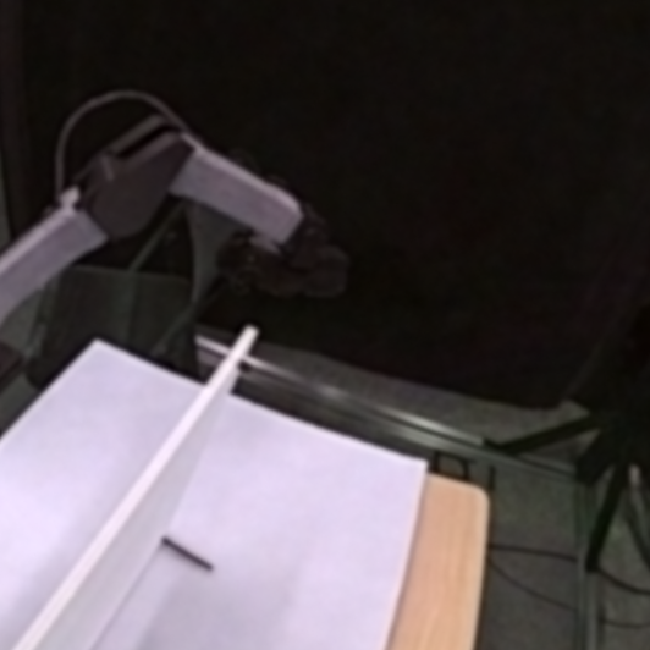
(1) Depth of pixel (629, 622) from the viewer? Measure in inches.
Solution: I'd say 41.7 inches.
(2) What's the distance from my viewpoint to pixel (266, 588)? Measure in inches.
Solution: Close to 18.1 inches.
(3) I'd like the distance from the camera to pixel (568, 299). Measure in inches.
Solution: Maybe 47.8 inches.
